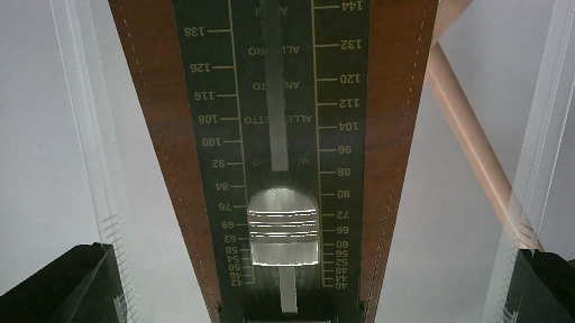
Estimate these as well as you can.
### Depth reading at the spot at pixel x=73, y=249?
1: 0.15 metres
2: 0.09 metres
2

### In this picture, how far from the camera is the spot at pixel x=562, y=206?
1: 0.23 metres
2: 0.48 metres
3: 0.71 metres
4: 0.33 metres
3

### What's the depth to the spot at pixel x=566, y=195?
1: 0.20 metres
2: 0.71 metres
3: 0.38 metres
2

### How far away does the spot at pixel x=54, y=123 sit from the point where this was shot?
1: 0.43 metres
2: 0.80 metres
3: 0.23 metres
4: 1.51 metres
2

### Compare the depth of the spot at pixel x=52, y=233 and the spot at pixel x=42, y=301. Which is farther?
1: the spot at pixel x=42, y=301
2: the spot at pixel x=52, y=233
2

